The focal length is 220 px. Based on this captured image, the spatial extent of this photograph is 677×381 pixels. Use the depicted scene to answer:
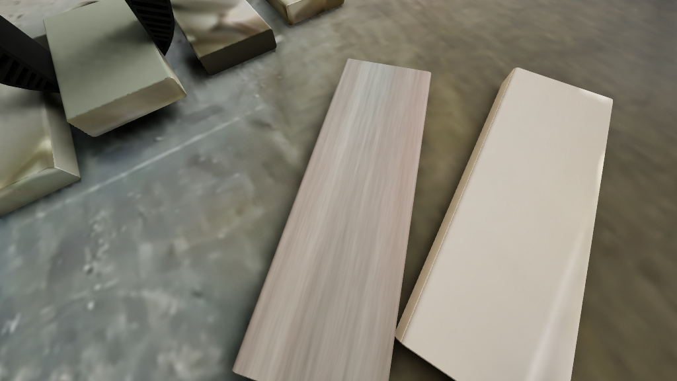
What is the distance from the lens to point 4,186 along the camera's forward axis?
0.304ft

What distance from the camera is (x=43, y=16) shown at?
14.1 centimetres

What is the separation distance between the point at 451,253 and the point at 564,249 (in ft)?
0.13

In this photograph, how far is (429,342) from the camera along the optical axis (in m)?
0.07

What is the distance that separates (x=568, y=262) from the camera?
0.08 metres

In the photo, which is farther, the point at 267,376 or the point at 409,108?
the point at 409,108

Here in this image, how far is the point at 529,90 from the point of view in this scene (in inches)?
4.31

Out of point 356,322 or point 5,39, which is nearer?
point 356,322

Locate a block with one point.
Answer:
[106, 84]

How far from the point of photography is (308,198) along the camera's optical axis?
8.8 cm

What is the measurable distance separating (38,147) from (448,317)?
188 millimetres

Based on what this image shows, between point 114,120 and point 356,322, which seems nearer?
point 356,322

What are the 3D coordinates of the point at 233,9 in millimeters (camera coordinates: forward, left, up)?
(142, 69, 118)

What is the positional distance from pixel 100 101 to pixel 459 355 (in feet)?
0.57

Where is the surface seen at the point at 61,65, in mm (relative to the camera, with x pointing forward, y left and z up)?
(108, 139, 63)

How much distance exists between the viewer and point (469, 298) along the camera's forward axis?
7.3cm

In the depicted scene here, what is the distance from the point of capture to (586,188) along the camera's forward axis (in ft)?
0.29
